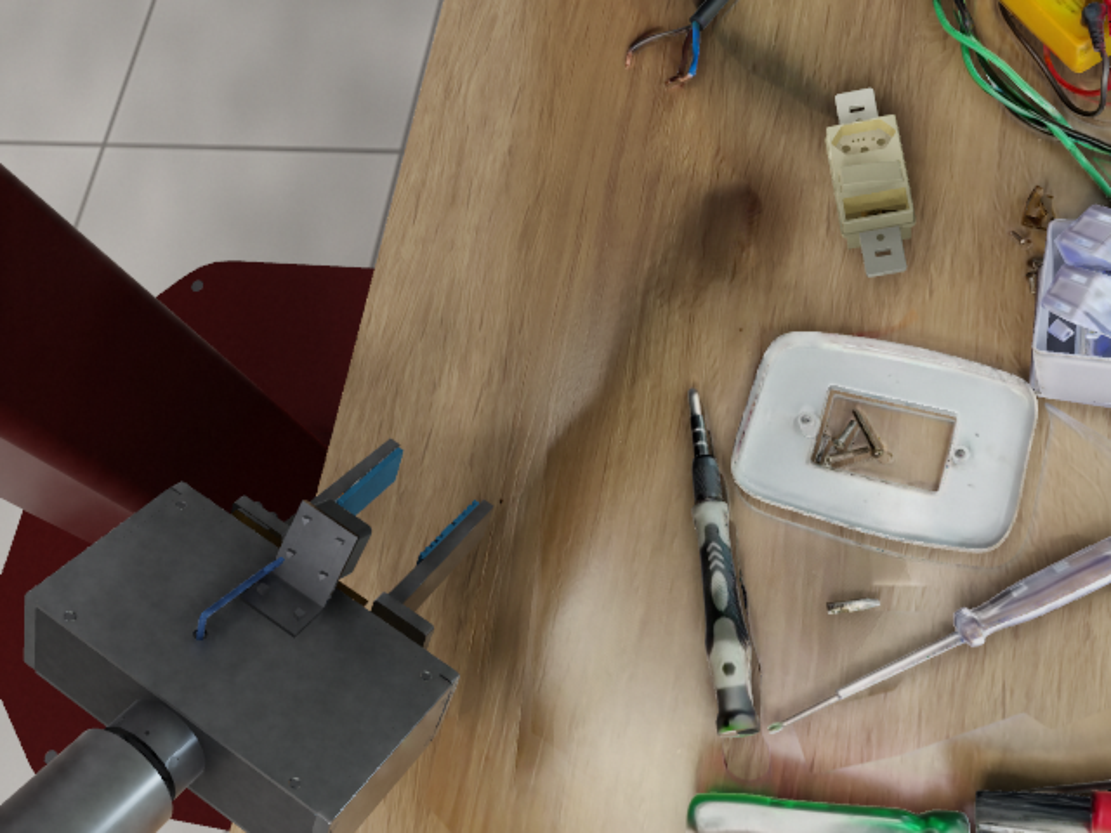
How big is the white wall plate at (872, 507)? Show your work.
Physical size ≈ 13.0 cm
Edge pixels: (746, 403), (1025, 473)
Apparent size = sqrt((1025 - 746)^2 + (473 - 403)^2) = 288 px
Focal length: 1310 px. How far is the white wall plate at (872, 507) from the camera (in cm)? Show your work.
Distance = focal length * physical size / apparent size = 1310 * 13.0 / 288 = 59.1 cm
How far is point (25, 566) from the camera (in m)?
1.206
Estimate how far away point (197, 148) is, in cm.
177.1
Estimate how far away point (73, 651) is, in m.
0.487
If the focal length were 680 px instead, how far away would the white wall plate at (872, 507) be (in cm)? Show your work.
Distance = focal length * physical size / apparent size = 680 * 13.0 / 288 = 30.7 cm
